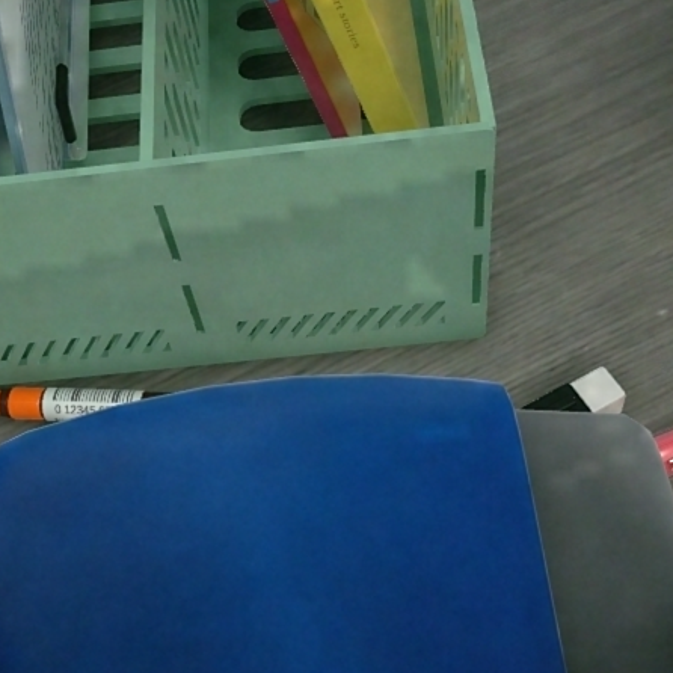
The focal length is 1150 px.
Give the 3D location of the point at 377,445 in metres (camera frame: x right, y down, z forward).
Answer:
(0.003, 0.008, 0.083)

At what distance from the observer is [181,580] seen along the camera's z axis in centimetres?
7.5

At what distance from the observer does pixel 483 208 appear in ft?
0.95

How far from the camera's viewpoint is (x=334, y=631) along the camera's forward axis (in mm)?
73

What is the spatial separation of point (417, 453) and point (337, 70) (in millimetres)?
291

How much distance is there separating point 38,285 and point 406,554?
0.24m

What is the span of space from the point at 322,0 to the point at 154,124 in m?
0.06

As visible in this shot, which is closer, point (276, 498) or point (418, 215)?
point (276, 498)

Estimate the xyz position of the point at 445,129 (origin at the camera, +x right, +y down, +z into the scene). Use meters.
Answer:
(0.025, -0.048, 0.265)

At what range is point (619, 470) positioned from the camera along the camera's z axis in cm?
8.4

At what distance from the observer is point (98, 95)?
1.332ft

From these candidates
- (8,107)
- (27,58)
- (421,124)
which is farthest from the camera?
(421,124)

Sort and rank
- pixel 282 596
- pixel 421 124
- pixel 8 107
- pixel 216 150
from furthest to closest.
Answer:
pixel 216 150 > pixel 421 124 > pixel 8 107 > pixel 282 596

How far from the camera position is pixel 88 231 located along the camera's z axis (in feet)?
0.94

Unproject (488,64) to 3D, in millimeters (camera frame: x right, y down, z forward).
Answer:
(52, -93, 398)

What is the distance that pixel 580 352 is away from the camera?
0.34 meters

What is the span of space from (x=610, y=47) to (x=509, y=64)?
35 millimetres

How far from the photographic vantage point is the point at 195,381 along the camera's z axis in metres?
0.34

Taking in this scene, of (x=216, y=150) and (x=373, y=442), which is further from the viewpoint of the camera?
(x=216, y=150)

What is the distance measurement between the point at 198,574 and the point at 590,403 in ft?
0.82

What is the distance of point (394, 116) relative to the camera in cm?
34.0

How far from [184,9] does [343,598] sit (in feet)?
1.02
